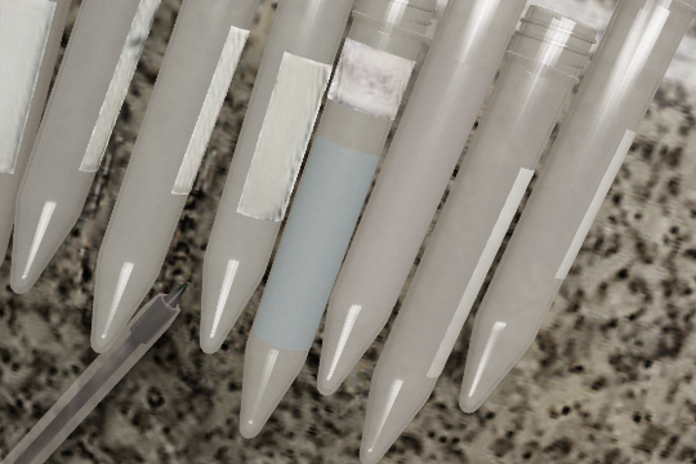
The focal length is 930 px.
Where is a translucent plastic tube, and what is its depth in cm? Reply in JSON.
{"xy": [514, 128], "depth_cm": 20.6}
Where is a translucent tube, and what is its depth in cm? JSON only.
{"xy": [420, 156], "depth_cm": 20.8}
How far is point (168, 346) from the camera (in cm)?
23.7
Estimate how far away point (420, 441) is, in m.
0.24
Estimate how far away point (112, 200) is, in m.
0.23
